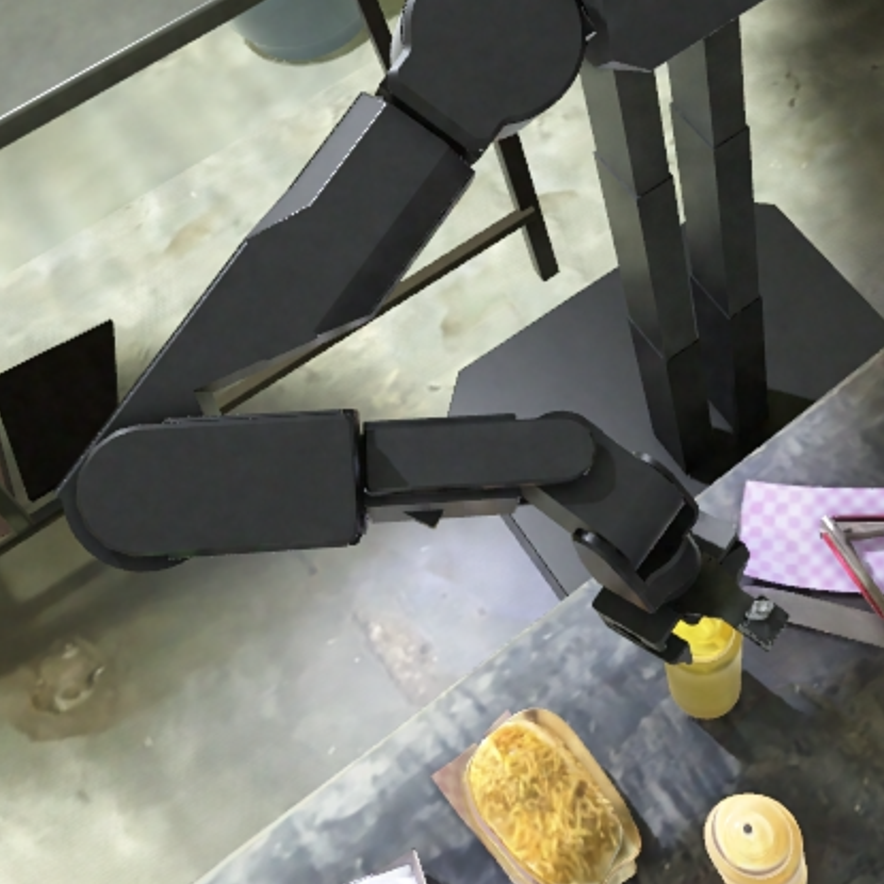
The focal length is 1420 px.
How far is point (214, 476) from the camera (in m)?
0.872
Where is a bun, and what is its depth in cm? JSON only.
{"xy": [546, 816], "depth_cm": 116.9}
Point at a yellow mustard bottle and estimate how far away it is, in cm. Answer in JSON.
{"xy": [708, 697], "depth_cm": 117.2}
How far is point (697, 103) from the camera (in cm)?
137.8
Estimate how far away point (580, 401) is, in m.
2.064
